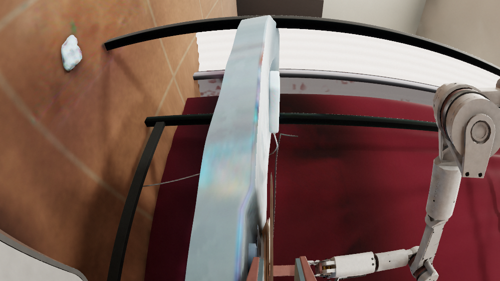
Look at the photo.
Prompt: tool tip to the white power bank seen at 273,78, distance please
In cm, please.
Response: 42.3 cm.

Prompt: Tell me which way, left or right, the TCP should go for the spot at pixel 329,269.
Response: Right.

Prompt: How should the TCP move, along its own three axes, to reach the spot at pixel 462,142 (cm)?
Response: Right 18.4 cm, then up 9.3 cm, then forward 2.8 cm.

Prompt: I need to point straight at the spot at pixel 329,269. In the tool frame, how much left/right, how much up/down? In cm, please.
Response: Right 10.3 cm, then down 14.2 cm.

